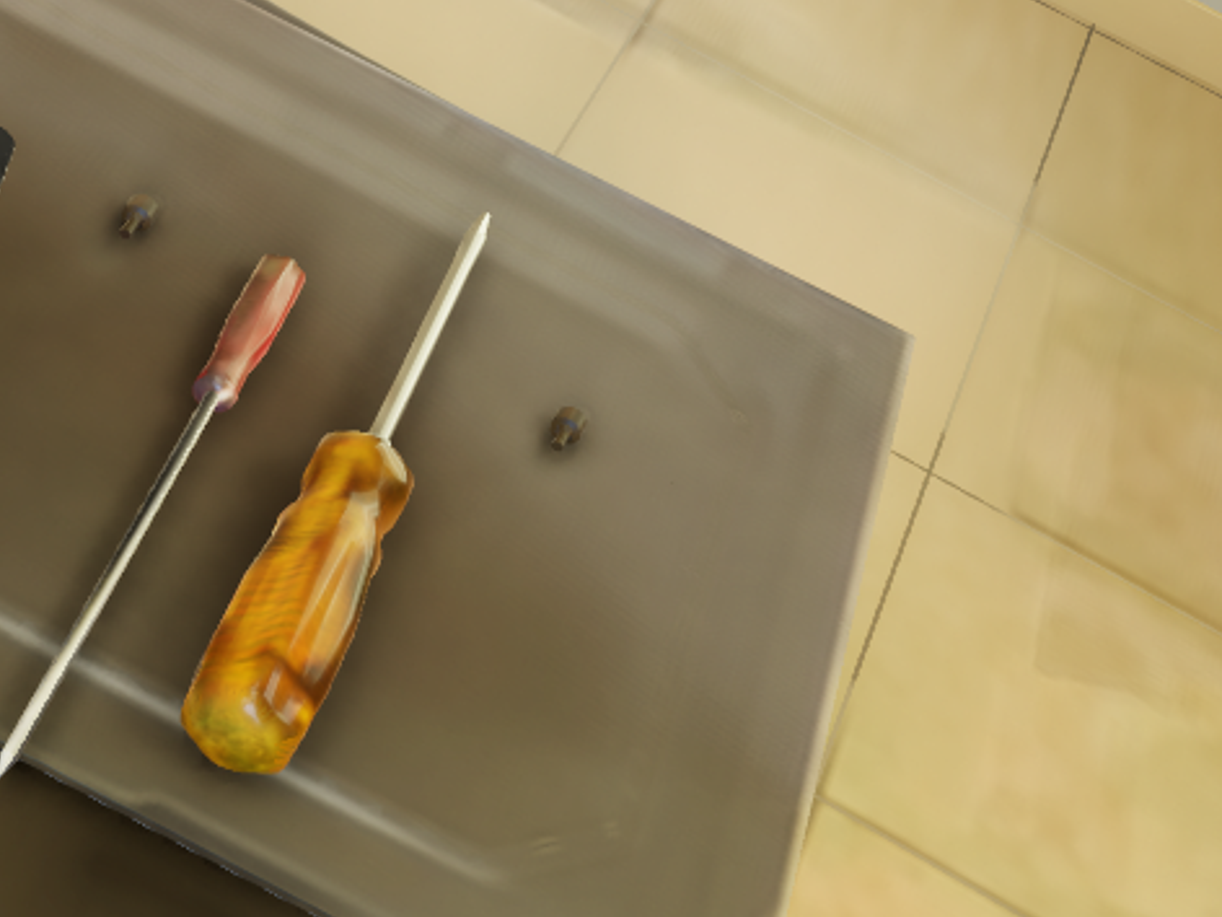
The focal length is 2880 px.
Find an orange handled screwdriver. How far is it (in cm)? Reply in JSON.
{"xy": [255, 667], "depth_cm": 67.9}
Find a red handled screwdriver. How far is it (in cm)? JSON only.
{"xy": [270, 312], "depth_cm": 80.0}
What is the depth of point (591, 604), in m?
0.773
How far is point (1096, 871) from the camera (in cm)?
195.3
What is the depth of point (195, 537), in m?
0.746
